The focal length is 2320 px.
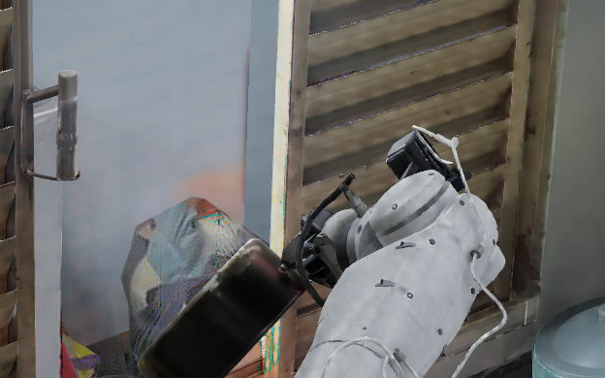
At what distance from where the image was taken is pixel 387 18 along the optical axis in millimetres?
2390

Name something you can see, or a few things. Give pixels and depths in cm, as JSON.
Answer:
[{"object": "grey lid", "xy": [572, 346], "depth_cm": 258.0}]

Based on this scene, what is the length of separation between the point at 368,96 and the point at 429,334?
2.280 ft

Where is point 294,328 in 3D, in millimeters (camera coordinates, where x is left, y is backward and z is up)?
(9, -2475, -149)

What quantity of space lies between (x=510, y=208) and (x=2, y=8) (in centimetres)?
77.9

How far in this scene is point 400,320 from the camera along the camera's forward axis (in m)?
1.76

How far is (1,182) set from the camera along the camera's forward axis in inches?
84.92

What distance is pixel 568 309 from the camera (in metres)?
2.67

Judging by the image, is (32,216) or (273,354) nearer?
(32,216)

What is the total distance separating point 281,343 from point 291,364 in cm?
3.5

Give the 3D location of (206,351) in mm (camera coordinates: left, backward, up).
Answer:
(86, -2067, -145)

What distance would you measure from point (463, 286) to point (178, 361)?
14.03 inches

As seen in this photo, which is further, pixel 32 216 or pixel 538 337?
pixel 538 337

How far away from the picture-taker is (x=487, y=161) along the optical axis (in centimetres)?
260.9

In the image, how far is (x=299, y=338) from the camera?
248.8 centimetres

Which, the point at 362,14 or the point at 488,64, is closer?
the point at 362,14

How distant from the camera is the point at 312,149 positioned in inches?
94.23

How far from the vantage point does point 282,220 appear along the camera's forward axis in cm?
240.5
